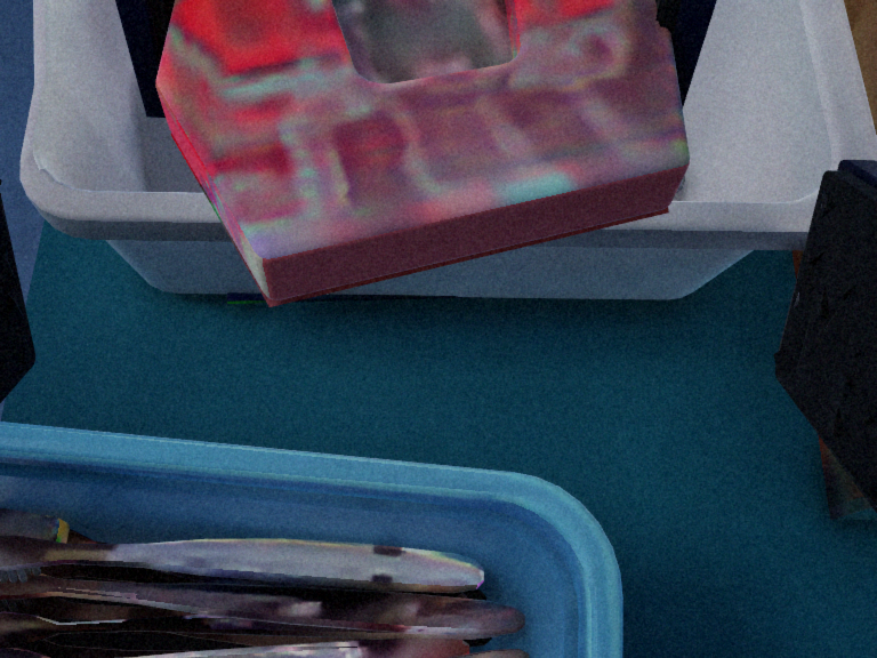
<question>What vertical offset, in the gripper frame, lies between the toothbrush @ <354, 616> and the gripper's approach axis? Tell me briefly.</question>
<answer>Just 161 millimeters down.</answer>
<question>Is the toothbrush @ <354, 616> left or right of the gripper, and by how much? Tell me briefly.</question>
<answer>Maybe 22 millimeters to the left.</answer>
<question>Gripper needs to go left or right to reach the spot at <239, 618>? Tell me briefly.</question>
<answer>Should be left.</answer>
<question>How far is the toothbrush @ <354, 616> from where the picture was taken? Tell me briefly.</question>
<answer>256 millimeters or so.</answer>
<question>Before grasping the spot at <295, 568>, what lateral and vertical alignment move is needed? Tell me briefly.</question>
<answer>Just 41 millimeters to the left and 150 millimeters down.</answer>
<question>The spot at <395, 242> — how much sideways and how much up or down to line up? Tell me briefly.</question>
<answer>Move the gripper 2 millimeters to the left and 0 millimeters up.</answer>
<question>In the image, to point at the spot at <239, 618>, up or down for the end effector? Tell me briefly.</question>
<answer>Go down to aim at the spot at <239, 618>.</answer>
<question>If the gripper moves 200 millimeters in the direction it points, is it still short of the spot at <295, 568>, or not?</question>
<answer>Nope</answer>
